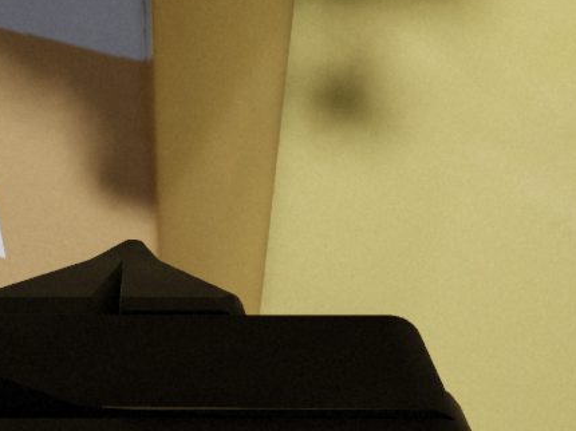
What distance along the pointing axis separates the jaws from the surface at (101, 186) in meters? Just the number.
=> 0.040
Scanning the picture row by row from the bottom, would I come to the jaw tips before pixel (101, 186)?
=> yes
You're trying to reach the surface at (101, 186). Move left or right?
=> left
